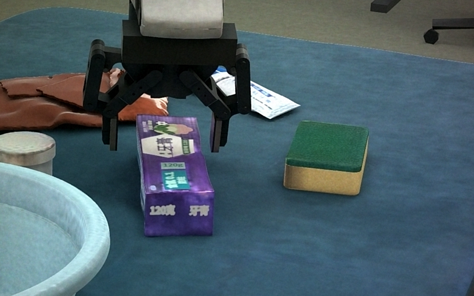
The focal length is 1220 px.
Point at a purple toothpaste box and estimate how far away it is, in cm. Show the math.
Position in the image: (176, 151)
Opposite edges: (140, 175), (207, 173)
Apparent span = √((207 - 140)² + (175 - 173)²) = 67 px
True span ≈ 5.6 cm
Depth = focal length × true span / apparent span = 1220 × 5.6 / 67 = 102.0 cm
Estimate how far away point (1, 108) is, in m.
1.248
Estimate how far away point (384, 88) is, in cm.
139.7
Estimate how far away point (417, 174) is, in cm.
114.9
